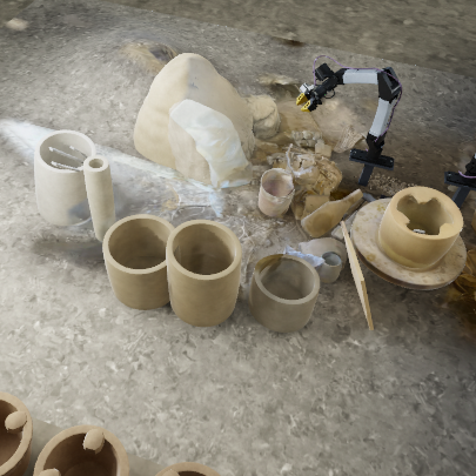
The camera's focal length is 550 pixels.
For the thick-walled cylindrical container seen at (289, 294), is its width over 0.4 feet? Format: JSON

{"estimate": true}

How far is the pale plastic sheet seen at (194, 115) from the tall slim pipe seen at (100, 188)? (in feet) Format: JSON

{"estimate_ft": 2.1}

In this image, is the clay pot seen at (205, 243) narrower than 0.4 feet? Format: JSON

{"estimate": false}

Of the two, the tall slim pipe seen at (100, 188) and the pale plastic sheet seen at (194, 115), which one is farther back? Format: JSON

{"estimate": "pale plastic sheet"}

